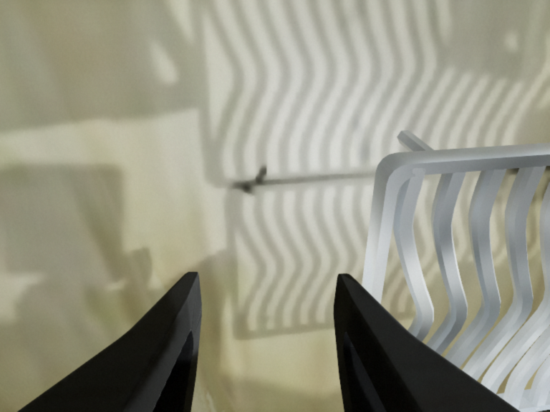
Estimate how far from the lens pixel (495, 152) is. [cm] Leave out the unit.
9.0
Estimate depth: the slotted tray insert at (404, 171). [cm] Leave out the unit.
8.5
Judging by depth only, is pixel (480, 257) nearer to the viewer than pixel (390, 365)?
no
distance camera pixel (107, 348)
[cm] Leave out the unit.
7.3
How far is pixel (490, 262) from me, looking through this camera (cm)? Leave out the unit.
10.1
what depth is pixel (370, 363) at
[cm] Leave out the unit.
8.1
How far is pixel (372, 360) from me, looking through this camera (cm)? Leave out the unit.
8.0
